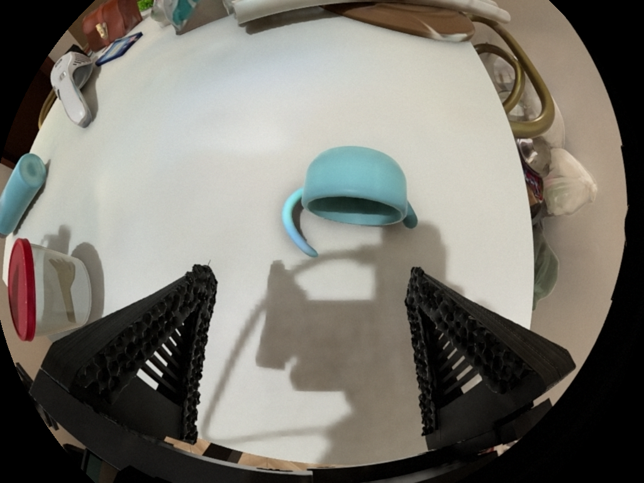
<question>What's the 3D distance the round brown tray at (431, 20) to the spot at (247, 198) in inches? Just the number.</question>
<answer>14.8</answer>
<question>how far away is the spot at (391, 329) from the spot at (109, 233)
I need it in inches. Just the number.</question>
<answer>10.9</answer>
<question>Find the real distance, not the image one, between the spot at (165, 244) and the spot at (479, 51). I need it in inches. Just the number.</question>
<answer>27.2</answer>
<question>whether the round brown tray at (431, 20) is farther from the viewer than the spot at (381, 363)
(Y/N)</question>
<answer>Y.</answer>
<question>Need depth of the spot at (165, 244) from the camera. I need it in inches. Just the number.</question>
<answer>6.4</answer>
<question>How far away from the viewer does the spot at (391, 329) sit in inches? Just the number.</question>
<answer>6.0</answer>
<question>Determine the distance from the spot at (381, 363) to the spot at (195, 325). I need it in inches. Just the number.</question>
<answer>5.2</answer>
